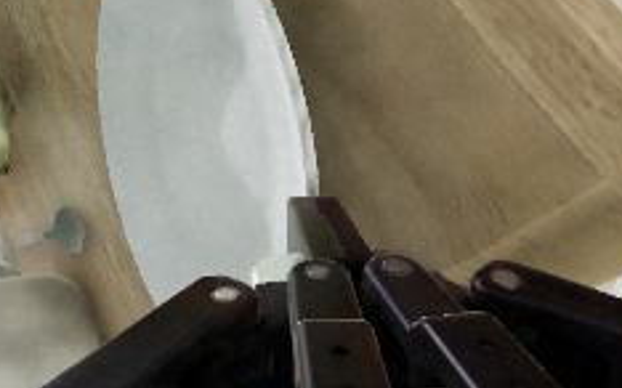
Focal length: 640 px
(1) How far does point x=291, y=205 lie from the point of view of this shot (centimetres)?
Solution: 16.1 centimetres or so.
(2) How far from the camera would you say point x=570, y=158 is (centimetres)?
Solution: It's roughly 16.1 centimetres from the lens.
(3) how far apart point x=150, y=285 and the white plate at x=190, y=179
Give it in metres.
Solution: approx 0.060 metres
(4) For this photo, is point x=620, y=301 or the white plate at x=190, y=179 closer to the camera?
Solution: Point x=620, y=301 is nearer the lens.
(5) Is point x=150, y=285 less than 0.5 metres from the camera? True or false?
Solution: True
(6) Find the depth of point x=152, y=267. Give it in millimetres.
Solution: Around 287 millimetres.
